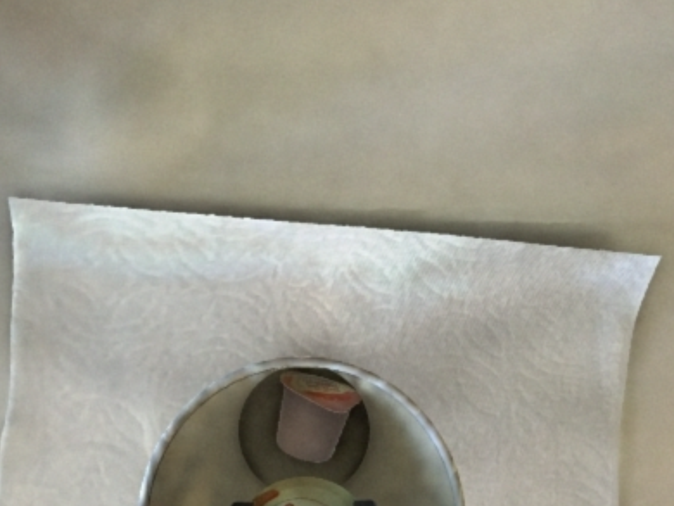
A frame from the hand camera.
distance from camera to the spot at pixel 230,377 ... 7 in.
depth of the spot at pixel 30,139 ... 11 in.
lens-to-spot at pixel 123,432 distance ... 11 in.
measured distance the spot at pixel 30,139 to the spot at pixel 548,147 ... 9 in.
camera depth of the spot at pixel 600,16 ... 12 in.
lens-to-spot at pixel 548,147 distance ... 11 in.
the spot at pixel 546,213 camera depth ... 11 in.
